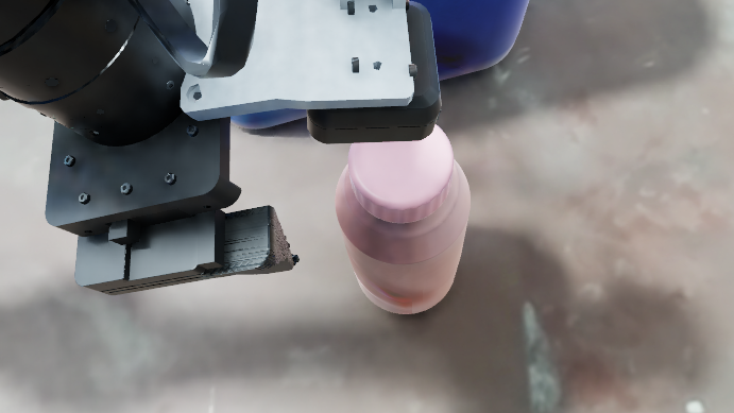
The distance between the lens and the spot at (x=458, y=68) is 599 mm.
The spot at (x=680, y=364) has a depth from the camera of 533 mm.
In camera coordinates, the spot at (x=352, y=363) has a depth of 548 mm.
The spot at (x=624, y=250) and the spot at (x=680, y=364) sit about 91 mm from each other.
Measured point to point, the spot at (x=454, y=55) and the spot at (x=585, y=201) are 153 mm apart.
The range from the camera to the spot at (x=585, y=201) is 580 mm.
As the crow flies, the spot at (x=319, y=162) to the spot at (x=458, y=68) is 135 mm.
